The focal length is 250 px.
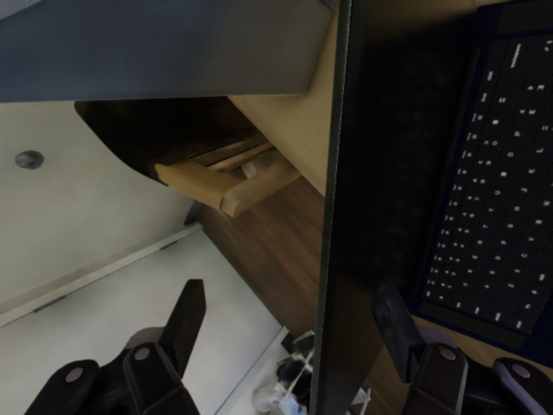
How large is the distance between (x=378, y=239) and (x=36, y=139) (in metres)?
0.92

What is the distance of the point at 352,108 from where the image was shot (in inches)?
3.89

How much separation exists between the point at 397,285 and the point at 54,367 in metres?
1.46

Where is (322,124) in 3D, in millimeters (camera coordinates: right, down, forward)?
(63, -112, 341)

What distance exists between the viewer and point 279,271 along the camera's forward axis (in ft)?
5.22

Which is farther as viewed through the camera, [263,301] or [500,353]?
[263,301]

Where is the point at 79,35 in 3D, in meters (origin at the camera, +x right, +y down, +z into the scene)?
(-0.094, -0.082, 0.120)

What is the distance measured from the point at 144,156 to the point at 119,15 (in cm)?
33.8

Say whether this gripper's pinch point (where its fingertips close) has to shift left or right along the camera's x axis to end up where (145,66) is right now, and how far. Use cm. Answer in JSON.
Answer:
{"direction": "left", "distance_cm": 8.5}

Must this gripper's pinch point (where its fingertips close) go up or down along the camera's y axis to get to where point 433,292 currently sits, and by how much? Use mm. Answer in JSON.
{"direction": "down", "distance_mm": 68}

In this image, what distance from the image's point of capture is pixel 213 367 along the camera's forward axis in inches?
53.49

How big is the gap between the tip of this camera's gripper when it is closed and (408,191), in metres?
0.12

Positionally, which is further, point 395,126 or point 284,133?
point 284,133

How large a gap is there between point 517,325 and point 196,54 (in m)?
0.41

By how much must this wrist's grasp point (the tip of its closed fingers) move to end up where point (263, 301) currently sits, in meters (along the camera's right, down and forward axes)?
(-0.094, 0.617, 1.613)

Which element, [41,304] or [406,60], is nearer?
[406,60]

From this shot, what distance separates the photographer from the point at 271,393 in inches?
47.57

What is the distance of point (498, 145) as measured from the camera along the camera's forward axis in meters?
0.24

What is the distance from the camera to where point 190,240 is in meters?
1.77

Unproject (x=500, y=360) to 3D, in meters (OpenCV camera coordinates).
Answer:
(0.071, 0.049, 0.080)

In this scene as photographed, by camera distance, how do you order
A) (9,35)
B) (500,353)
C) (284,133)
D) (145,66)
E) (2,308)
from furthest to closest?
(2,308), (500,353), (284,133), (145,66), (9,35)

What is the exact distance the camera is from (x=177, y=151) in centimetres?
44.5

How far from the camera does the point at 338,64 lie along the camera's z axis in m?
0.09

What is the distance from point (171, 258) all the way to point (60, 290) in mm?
551

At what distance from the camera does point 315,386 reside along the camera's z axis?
0.15 m

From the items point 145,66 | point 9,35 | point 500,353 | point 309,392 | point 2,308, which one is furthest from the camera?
point 309,392

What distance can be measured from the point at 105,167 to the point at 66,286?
0.75 m
